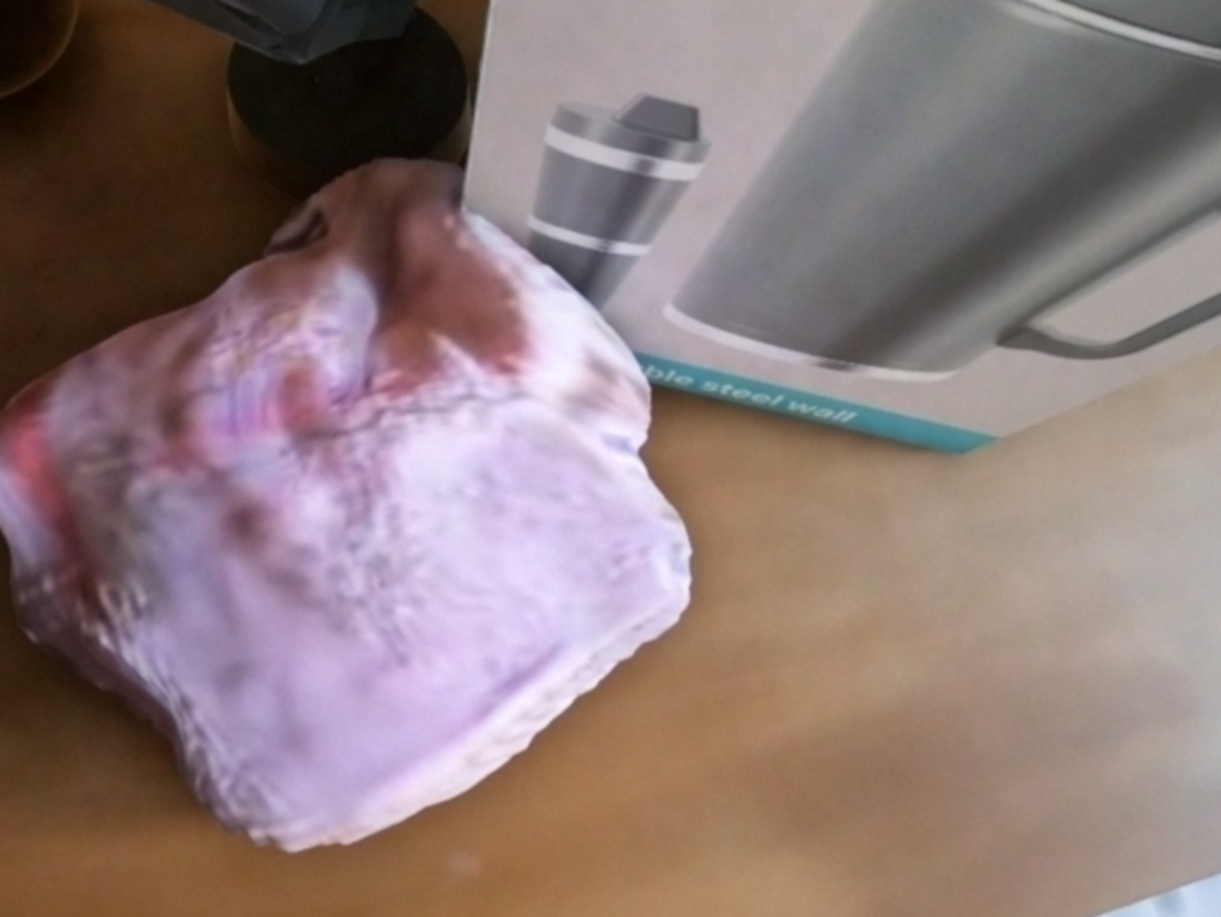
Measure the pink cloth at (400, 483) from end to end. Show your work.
Physical size: about 12.9 cm
Edges: (98, 687), (619, 337)
Size in pixels = sqrt((619 - 98)^2 + (687 - 337)^2) = 628 px
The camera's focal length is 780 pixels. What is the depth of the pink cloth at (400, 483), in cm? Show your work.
Depth = focal length * physical size / size in pixels = 780 * 12.9 / 628 = 16.0 cm
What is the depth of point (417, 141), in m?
0.23
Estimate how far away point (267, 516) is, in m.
0.14
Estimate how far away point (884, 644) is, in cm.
20.9
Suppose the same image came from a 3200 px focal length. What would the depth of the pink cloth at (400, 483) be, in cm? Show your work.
Depth = focal length * physical size / size in pixels = 3200 * 12.9 / 628 = 65.7 cm
